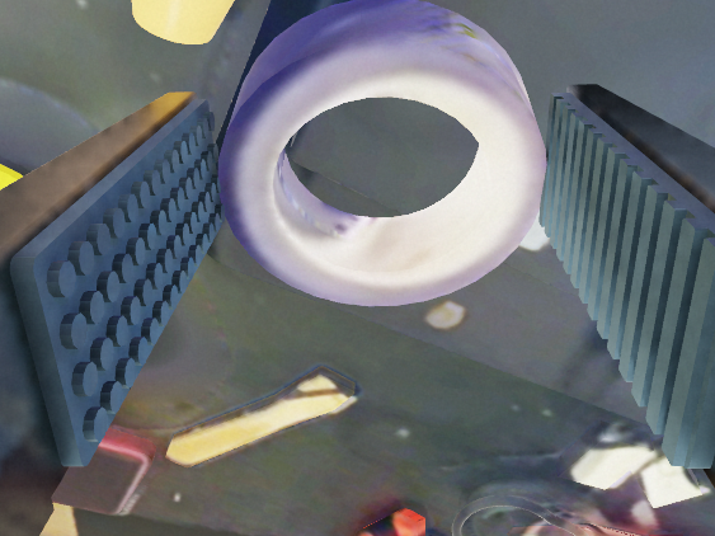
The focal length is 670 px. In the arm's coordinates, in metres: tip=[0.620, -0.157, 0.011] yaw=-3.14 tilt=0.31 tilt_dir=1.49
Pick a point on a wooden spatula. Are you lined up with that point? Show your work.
Wooden spatula: at (327, 390)
Spot straight below the gripper: (387, 11)
Error right in the image ≈ -0.027 m
Error up in the image ≈ -0.178 m
Image right, in the arm's axes = (cos(yaw), sin(yaw)) = (cos(-3.14), sin(-3.14)) = (-1.000, -0.002)
Image up, in the arm's axes = (-sin(yaw), cos(yaw)) = (0.002, -1.000)
Move = error right * image right + error up * image up = -0.027 * (-1.000, -0.002) + (-0.178) * (0.002, -1.000) = (0.027, 0.178) m
Target = tip + move = (0.620, -0.157) + (0.027, 0.178) = (0.647, 0.021) m
Length of the move = sqrt(0.027^2 + 0.178^2) = 0.180 m
Lined up (within 0.02 m)? 0.180 >= 0.02, so no
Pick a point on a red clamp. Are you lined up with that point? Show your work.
Red clamp: at (401, 527)
Spot straight below the gripper: (387, 11)
Error right in the image ≈ 0.007 m
Error up in the image ≈ -0.289 m
Image right, in the arm's axes = (cos(yaw), sin(yaw)) = (cos(-3.14), sin(-3.14)) = (-1.000, -0.002)
Image up, in the arm's axes = (-sin(yaw), cos(yaw)) = (0.002, -1.000)
Move = error right * image right + error up * image up = 0.007 * (-1.000, -0.002) + (-0.289) * (0.002, -1.000) = (-0.008, 0.289) m
Target = tip + move = (0.620, -0.157) + (-0.008, 0.289) = (0.612, 0.132) m
Length of the move = sqrt((-0.008)^2 + 0.289^2) = 0.289 m
Lined up (within 0.02 m)? 0.289 >= 0.02, so no
